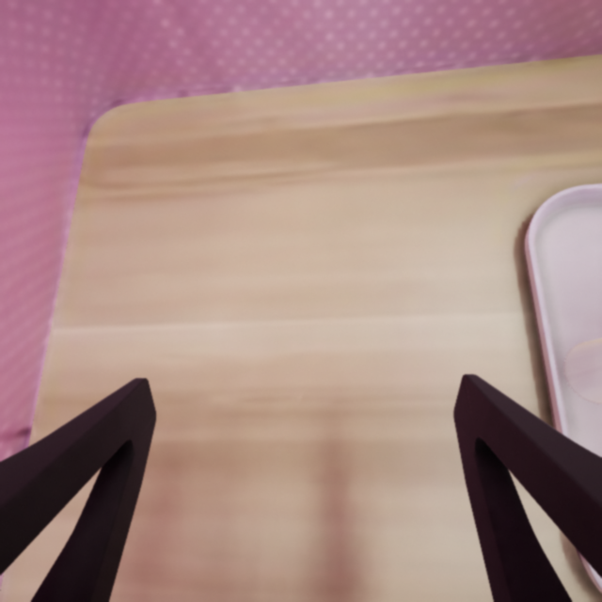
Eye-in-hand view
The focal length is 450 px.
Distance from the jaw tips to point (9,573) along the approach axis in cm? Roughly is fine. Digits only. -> 4
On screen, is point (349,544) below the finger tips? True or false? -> True.
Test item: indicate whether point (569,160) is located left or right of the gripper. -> right
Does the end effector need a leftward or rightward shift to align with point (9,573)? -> left
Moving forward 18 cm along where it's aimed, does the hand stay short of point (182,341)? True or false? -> False.
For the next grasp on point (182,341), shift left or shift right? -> left
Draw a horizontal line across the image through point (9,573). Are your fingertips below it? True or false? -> False.
